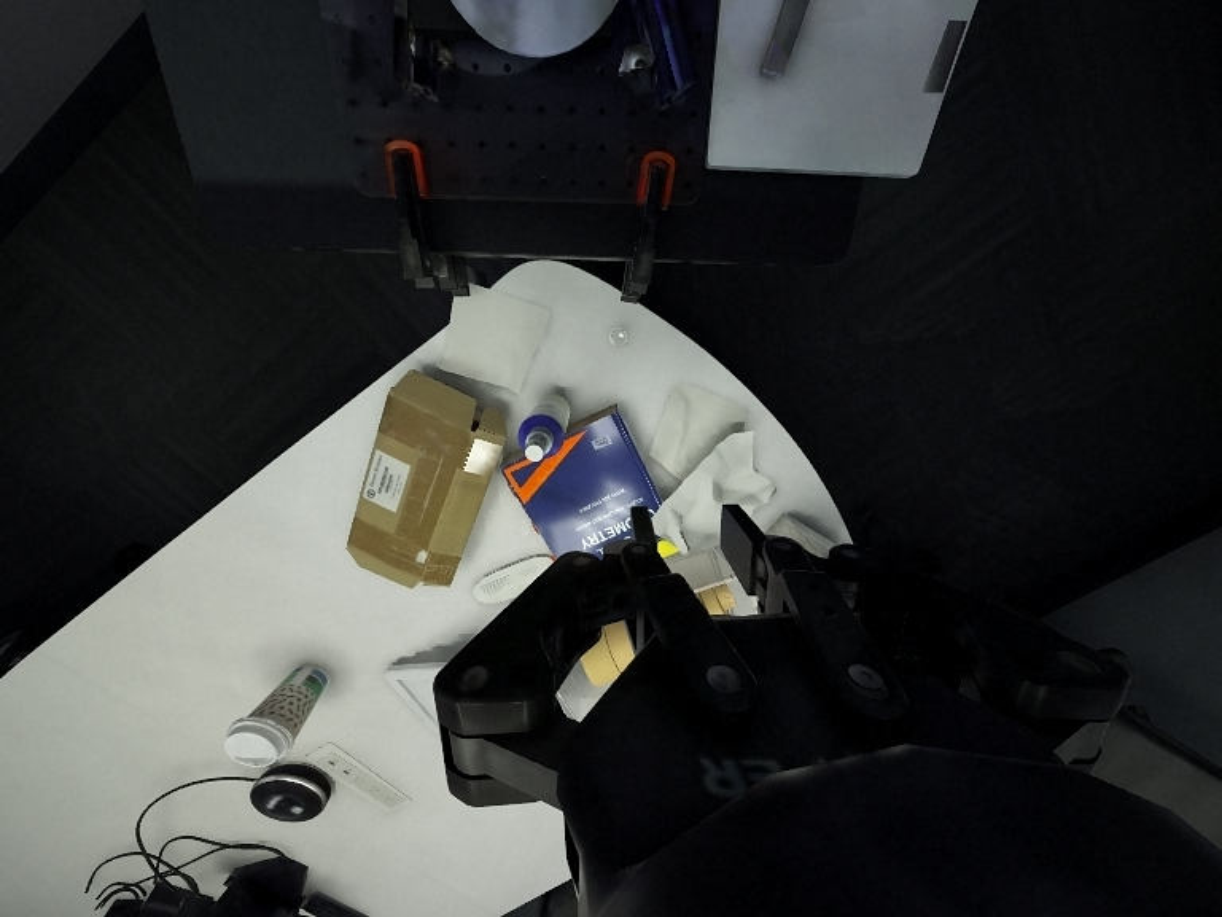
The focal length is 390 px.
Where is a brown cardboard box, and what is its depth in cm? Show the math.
Pixel: (443, 472)
Endpoints: (369, 463), (480, 504)
Size in pixels = sqrt((480 - 369)**2 + (504 - 463)**2) = 118 px
Real size ~ 15.5 cm
Depth = focal length * real size / size in pixels = 390 * 15.5 / 118 = 51.2 cm
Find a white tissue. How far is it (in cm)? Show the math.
Pixel: (495, 325)
Endpoints: (450, 324), (534, 350)
Size in pixels = sqrt((534 - 450)**2 + (350 - 324)**2) = 88 px
Real size ~ 11.3 cm
Depth = focal length * real size / size in pixels = 390 * 11.3 / 88 = 50.1 cm
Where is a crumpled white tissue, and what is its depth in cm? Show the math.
Pixel: (734, 475)
Endpoints: (671, 544), (752, 463)
Size in pixels = sqrt((752 - 671)**2 + (544 - 463)**2) = 115 px
Real size ~ 17.3 cm
Depth = focal length * real size / size in pixels = 390 * 17.3 / 115 = 58.7 cm
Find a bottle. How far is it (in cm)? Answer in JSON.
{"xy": [538, 432], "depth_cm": 40.1}
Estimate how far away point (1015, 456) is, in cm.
142.7
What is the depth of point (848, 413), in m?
1.338
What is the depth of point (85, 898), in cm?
87.3
